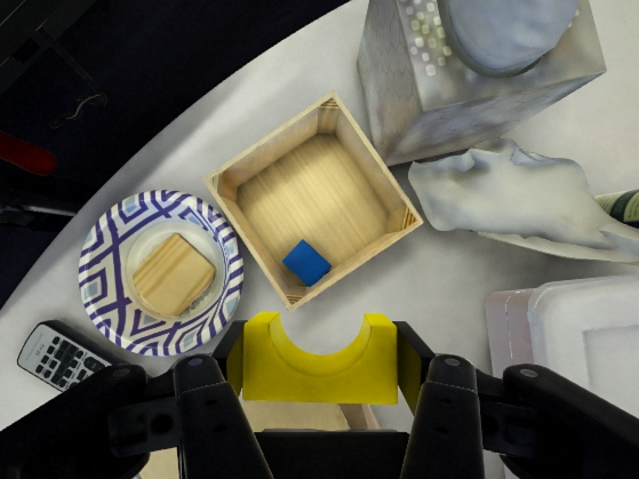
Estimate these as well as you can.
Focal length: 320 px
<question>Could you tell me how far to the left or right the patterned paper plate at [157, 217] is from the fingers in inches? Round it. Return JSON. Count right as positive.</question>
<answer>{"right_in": -6}</answer>
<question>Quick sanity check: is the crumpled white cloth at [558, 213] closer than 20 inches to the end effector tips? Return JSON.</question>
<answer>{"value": true}</answer>
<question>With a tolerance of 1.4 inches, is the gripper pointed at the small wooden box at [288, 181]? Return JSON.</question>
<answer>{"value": false}</answer>
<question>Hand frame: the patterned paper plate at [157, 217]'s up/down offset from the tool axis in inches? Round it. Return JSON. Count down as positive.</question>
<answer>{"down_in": -2}</answer>
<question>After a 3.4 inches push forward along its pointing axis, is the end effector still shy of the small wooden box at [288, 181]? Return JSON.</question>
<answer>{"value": true}</answer>
